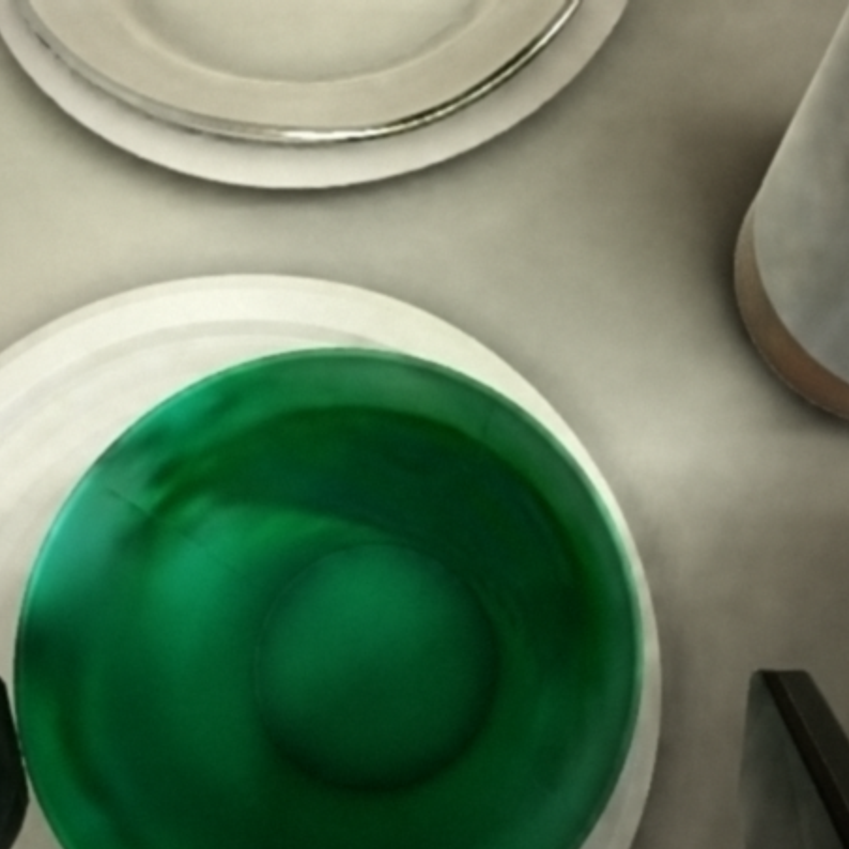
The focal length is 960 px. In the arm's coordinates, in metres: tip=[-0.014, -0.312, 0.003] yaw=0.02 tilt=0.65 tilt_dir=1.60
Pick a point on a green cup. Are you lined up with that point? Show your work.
Green cup: at (292, 549)
Going straight down, the gripper lands at: (408, 680)
Error right in the picture ~ -0.022 m
Error up in the picture ~ 0.025 m
Picture right, in the arm's axes = (cos(yaw), sin(yaw)) = (cos(0.02), sin(0.02)) = (1.000, 0.020)
Picture up, in the arm's axes = (-sin(yaw), cos(yaw)) = (-0.020, 1.000)
Move = error right * picture right + error up * picture up = -0.022 * (1.000, 0.020) + 0.025 * (-0.020, 1.000) = (-0.022, 0.025) m
Goal = tip + move = (-0.014, -0.312) + (-0.022, 0.025) = (-0.036, -0.287) m
Length of the move = sqrt((-0.022)**2 + 0.025**2) = 0.033 m
Lined up (within 0.02 m)? 0.033 >= 0.02, so no
